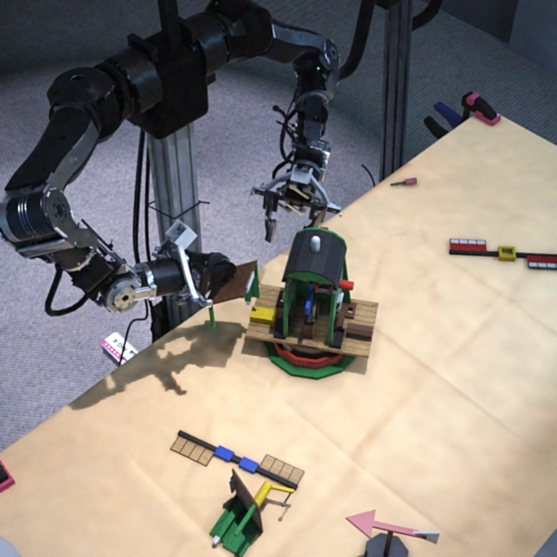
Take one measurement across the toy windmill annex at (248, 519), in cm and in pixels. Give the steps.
True span ~ 10.7 cm
Endpoints: (236, 554), (261, 486)
Apparent span = sqrt((261 - 236)**2 + (554 - 486)**2) = 72 px
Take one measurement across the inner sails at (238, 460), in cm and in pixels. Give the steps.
True span ~ 22.0 cm
Endpoints: (173, 442), (301, 478)
Apparent span = sqrt((301 - 173)**2 + (478 - 442)**2) = 133 px
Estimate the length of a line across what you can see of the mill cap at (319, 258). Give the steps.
True span ~ 8.9 cm
Endpoints: (289, 252), (343, 264)
Apparent span = sqrt((343 - 289)**2 + (264 - 252)**2) = 55 px
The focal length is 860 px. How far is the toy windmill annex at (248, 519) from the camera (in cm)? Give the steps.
Depth = focal length * true span / apparent span = 860 * 10.7 / 72 = 127.8 cm
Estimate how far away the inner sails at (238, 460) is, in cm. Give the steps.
Depth = focal length * true span / apparent span = 860 * 22.0 / 133 = 142.3 cm
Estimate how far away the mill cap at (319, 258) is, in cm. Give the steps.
Depth = focal length * true span / apparent span = 860 * 8.9 / 55 = 139.2 cm
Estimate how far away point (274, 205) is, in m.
1.550
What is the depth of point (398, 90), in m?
2.120
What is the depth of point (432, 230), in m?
1.715
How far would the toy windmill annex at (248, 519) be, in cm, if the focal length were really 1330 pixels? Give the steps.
Depth = focal length * true span / apparent span = 1330 * 10.7 / 72 = 197.7 cm
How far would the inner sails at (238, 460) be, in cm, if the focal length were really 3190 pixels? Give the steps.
Depth = focal length * true span / apparent span = 3190 * 22.0 / 133 = 527.7 cm
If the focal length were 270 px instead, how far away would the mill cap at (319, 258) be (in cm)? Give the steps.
Depth = focal length * true span / apparent span = 270 * 8.9 / 55 = 43.7 cm
